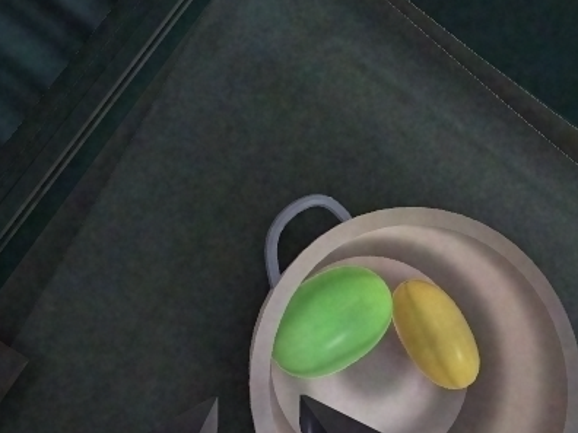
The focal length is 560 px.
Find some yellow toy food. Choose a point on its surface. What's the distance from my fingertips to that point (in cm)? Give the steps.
Where the fingertips would meet: pixel (257, 417), depth ≈ 17.9 cm
Yellow toy food: pixel (426, 336), depth ≈ 22.2 cm
Forward = object depth - fingertip depth = 22.2 - 17.9 = 4.3 cm
Right of the fingertips ≈ 6.8 cm
Down from the fingertips ≈ -1.6 cm
Total distance = √(forward² + right² + down²) = √(4.3² + 6.8² + (-1.6)²) = 8.2 cm
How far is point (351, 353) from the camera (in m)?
0.216
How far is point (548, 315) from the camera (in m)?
0.216
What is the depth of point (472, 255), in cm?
23.2
